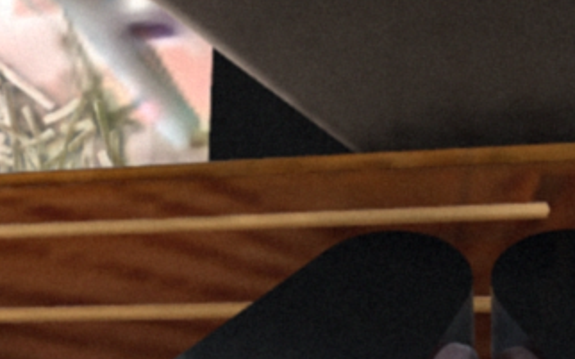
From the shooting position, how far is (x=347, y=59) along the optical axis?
0.838 ft

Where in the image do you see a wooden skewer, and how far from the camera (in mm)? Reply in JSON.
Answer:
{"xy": [215, 222], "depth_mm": 191}

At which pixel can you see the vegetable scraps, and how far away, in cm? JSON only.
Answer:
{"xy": [22, 138], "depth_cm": 109.5}

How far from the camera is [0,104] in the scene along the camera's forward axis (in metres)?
1.110

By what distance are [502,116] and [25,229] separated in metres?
0.140

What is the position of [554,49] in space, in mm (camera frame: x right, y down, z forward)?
(56, -27, 243)

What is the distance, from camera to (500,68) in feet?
0.846

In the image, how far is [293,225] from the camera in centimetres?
18.7

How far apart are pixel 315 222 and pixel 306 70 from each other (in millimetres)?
85

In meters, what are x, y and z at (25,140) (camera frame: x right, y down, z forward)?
(-0.232, -0.035, 1.095)

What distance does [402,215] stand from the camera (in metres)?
0.181

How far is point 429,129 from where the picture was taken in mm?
314

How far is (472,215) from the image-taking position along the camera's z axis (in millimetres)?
177

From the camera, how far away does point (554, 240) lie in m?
0.147
